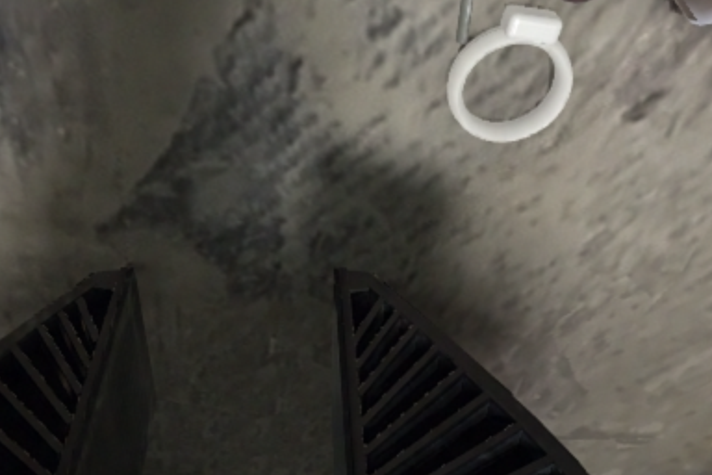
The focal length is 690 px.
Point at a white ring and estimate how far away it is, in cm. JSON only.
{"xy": [508, 32], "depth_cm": 11.4}
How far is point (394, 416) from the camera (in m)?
0.074
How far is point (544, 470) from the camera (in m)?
0.066
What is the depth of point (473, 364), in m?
0.075
